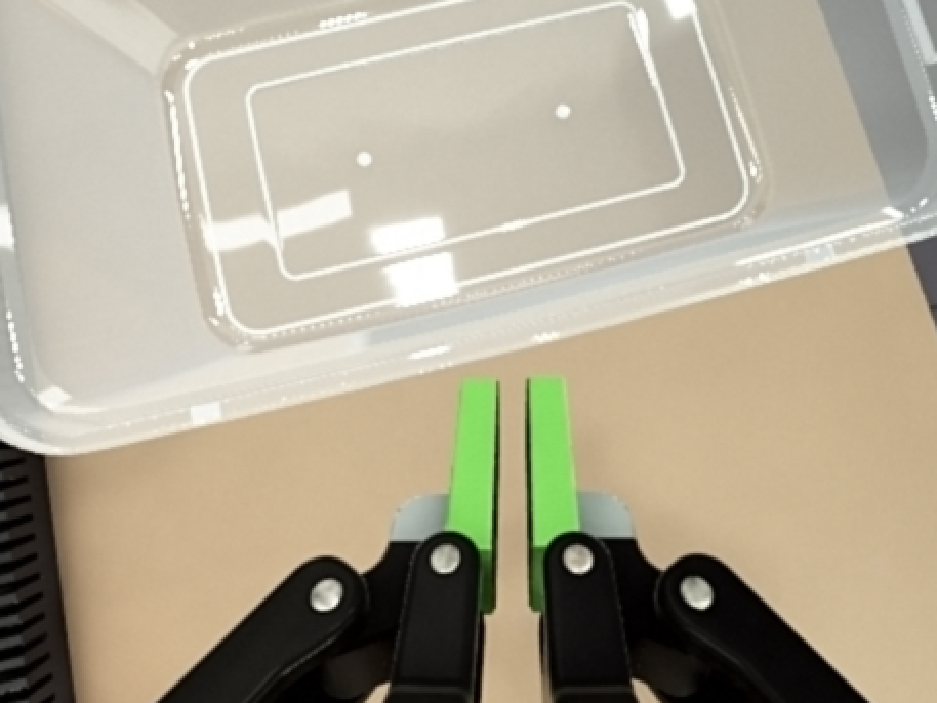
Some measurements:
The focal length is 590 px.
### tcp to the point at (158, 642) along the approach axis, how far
2.6 centimeters

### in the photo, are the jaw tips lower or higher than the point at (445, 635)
higher

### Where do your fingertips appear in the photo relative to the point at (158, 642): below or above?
above

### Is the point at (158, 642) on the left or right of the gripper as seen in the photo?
left

